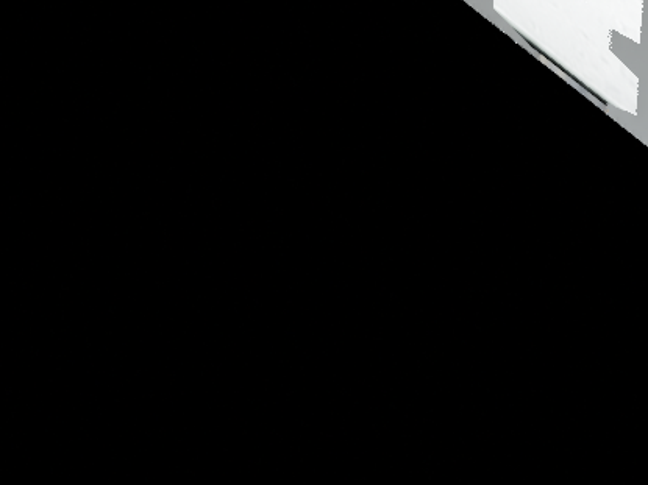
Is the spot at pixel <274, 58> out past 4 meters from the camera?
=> Nope.
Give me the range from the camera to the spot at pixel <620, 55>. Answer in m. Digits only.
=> 1.86
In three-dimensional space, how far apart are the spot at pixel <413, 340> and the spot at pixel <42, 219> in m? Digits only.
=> 0.38
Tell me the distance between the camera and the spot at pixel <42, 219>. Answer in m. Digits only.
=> 2.53
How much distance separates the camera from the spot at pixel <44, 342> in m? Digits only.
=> 2.62
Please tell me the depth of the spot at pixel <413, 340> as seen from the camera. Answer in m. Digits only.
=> 2.21
